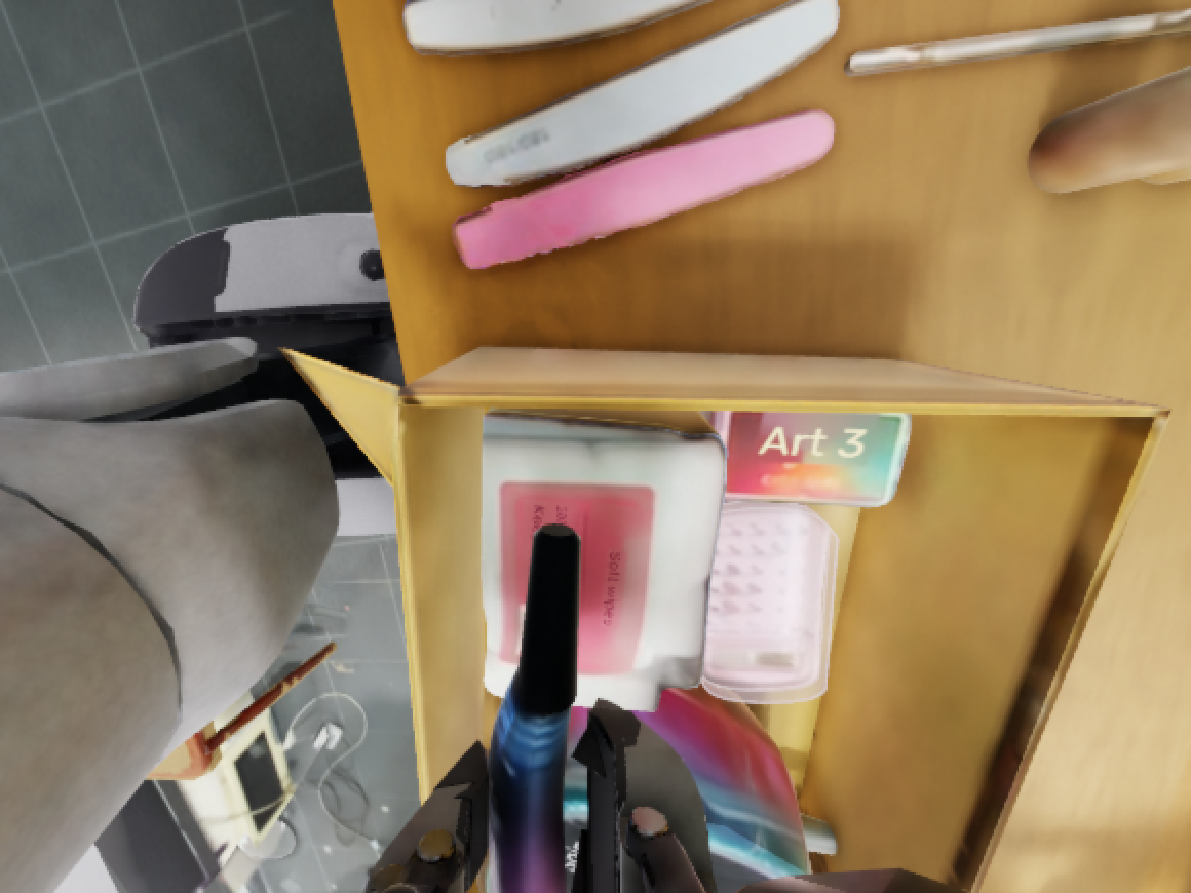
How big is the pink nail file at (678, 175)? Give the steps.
Physical size ≈ 18.1 cm
Edges: (458, 250), (833, 124)
Size in pixels = √((833 - 458)² + (250 - 124)²) = 396 px
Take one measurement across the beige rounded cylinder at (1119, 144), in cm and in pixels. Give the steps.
Physical size ≈ 3.2 cm
Edges: (1104, 98), (1131, 178)
Size in pixels = √((1131 - 1104)² + (178 - 98)²) = 84 px
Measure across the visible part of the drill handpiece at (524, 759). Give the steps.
Physical size ≈ 2.2 cm
Edges: (488, 758), (566, 761)
Size in pixels = √((566 - 488)² + (761 - 758)²) = 78 px
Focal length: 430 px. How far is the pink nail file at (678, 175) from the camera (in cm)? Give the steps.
Distance from the camera = focal length × physical size / size in pixels = 430 × 18.1 / 396 = 19.7 cm
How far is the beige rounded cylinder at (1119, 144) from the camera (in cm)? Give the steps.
Distance from the camera = focal length × physical size / size in pixels = 430 × 3.2 / 84 = 16.4 cm
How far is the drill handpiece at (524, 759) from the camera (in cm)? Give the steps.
Distance from the camera = focal length × physical size / size in pixels = 430 × 2.2 / 78 = 12.1 cm
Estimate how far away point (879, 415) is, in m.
0.19
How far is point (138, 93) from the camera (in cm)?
101.3
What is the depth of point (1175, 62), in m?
0.18
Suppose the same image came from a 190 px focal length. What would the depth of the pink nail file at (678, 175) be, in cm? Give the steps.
Distance from the camera = focal length × physical size / size in pixels = 190 × 18.1 / 396 = 8.7 cm
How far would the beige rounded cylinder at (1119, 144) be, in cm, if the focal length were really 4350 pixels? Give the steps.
Distance from the camera = focal length × physical size / size in pixels = 4350 × 3.2 / 84 = 165.7 cm
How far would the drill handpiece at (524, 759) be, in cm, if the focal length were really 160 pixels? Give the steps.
Distance from the camera = focal length × physical size / size in pixels = 160 × 2.2 / 78 = 4.5 cm
